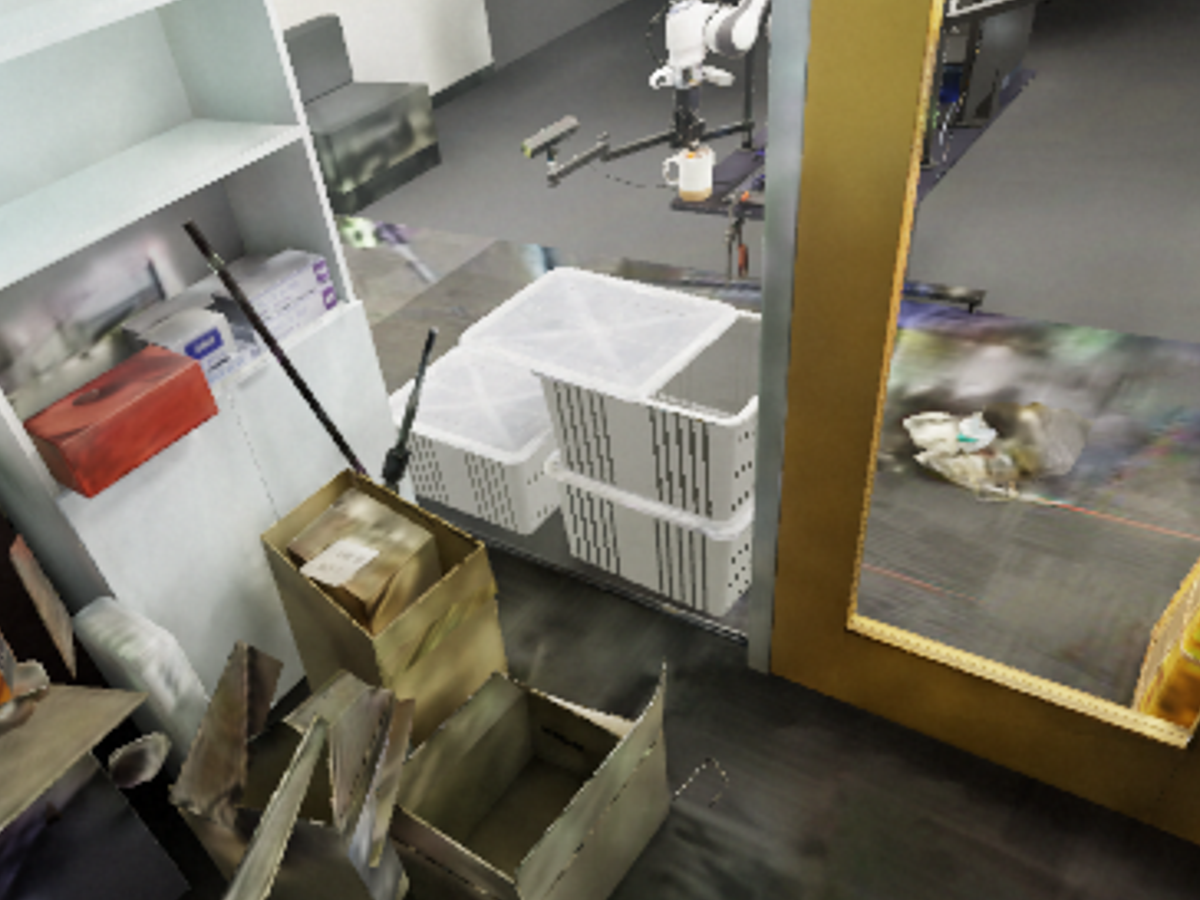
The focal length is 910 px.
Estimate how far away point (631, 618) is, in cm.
240.0
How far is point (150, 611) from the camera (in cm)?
197.1
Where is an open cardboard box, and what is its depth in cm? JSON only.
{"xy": [496, 835], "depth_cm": 198.5}
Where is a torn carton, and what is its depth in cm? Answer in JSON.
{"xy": [331, 835], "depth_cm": 163.2}
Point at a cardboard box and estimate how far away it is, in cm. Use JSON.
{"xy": [423, 667], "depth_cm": 185.3}
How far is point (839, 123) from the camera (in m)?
1.332
